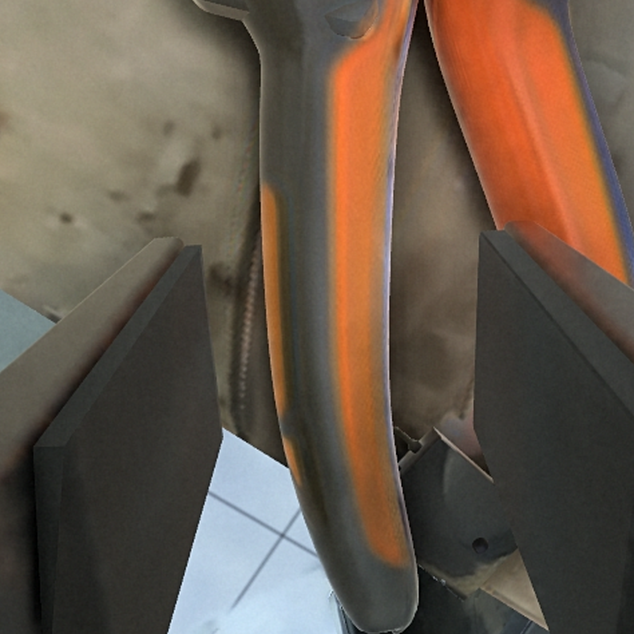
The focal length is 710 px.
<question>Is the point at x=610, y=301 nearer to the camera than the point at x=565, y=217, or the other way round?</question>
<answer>the point at x=610, y=301</answer>
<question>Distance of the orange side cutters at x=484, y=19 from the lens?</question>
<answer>0.099 m</answer>
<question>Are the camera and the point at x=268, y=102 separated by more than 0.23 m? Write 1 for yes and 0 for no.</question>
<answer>0</answer>
